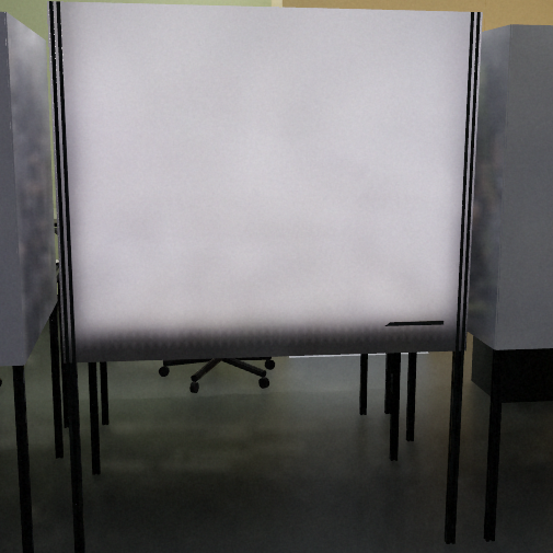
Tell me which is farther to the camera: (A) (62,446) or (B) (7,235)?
(A) (62,446)

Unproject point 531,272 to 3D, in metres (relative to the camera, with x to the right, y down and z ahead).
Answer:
(0.805, -0.014, 2.917)

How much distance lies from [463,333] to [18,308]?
1.360 m

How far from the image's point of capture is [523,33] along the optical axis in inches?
109.73

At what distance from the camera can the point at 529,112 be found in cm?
283.0

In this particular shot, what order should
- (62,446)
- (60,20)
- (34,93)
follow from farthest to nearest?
(62,446) → (34,93) → (60,20)

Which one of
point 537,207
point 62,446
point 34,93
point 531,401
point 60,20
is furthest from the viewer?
point 531,401

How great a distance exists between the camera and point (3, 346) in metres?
2.741

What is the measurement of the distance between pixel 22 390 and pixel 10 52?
974 mm

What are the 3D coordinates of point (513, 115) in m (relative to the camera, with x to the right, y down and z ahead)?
(0.719, -0.489, 2.825)

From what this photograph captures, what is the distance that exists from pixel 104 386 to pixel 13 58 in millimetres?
1890

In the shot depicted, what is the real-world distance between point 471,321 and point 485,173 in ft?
1.677

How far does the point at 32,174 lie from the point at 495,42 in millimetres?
1535

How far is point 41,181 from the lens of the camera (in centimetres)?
328.7

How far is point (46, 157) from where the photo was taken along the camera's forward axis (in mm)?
3477

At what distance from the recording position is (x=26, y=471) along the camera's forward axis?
281.8 cm

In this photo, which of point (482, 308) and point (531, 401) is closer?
point (482, 308)

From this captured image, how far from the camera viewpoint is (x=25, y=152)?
9.545 feet

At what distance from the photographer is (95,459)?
365.8 centimetres

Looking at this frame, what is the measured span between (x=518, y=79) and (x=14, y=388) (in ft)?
5.799

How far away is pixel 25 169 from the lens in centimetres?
289.9

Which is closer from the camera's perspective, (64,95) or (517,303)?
(64,95)

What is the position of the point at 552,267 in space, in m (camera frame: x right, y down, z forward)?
(0.873, -0.028, 2.923)
